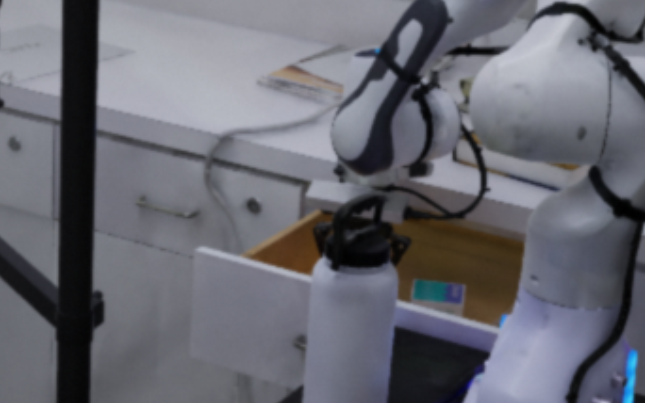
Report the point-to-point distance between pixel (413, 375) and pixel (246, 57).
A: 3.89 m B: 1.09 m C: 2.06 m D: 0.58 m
B
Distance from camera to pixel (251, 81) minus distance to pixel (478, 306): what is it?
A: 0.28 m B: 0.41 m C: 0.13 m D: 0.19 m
B
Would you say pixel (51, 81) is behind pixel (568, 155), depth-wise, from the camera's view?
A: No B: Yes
B
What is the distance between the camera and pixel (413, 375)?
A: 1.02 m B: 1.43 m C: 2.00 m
C
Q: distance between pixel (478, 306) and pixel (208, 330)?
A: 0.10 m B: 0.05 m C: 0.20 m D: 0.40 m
D
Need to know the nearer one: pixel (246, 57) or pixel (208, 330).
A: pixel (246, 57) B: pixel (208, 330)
B
